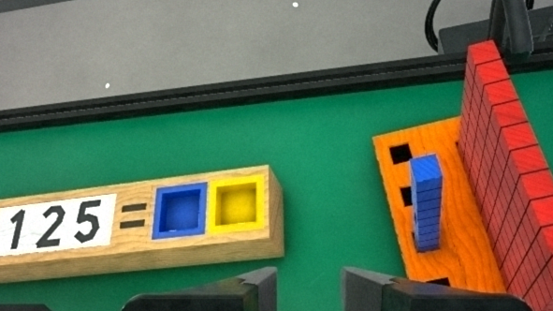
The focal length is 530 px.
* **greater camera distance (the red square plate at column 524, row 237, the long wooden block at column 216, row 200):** long wooden block
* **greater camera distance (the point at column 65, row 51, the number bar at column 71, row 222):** point at column 65, row 51
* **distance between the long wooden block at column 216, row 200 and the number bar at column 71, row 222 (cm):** 12.5
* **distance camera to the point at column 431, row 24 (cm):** 126.7
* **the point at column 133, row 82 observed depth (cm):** 168.2
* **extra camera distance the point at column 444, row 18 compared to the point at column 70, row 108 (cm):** 95.3
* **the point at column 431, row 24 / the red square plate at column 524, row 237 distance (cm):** 107.3
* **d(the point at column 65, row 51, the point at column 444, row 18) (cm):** 124.3
